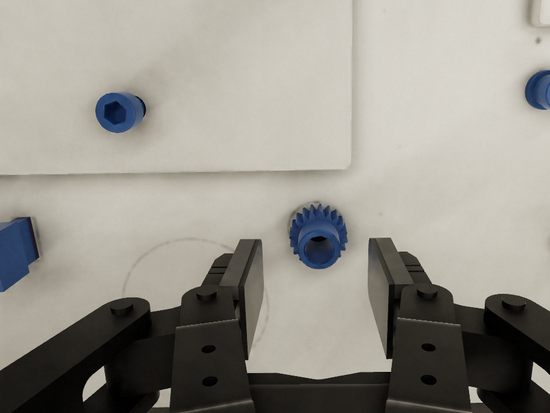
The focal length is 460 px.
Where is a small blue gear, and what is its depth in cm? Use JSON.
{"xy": [334, 227], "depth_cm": 17.5}
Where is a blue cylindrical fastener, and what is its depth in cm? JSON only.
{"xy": [127, 107], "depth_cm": 14.5}
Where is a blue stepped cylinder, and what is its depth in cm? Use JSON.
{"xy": [539, 87], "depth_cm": 16.1}
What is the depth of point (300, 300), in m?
0.20
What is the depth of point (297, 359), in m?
0.20
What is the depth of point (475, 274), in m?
0.19
